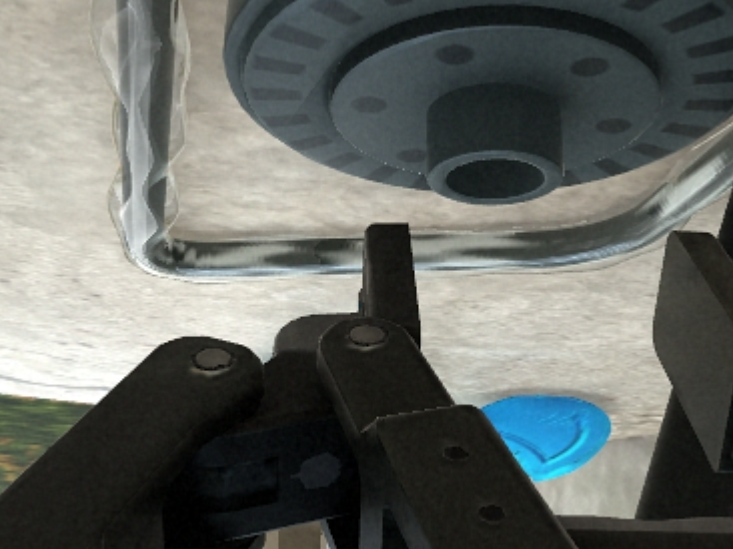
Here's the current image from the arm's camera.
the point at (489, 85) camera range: 8.5 in
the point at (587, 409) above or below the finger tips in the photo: below
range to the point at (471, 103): 8.5 in
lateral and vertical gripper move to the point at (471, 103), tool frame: left: 0.2 in and up: 0.6 in
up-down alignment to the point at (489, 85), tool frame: up: 0.7 in
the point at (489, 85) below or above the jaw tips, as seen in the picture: above
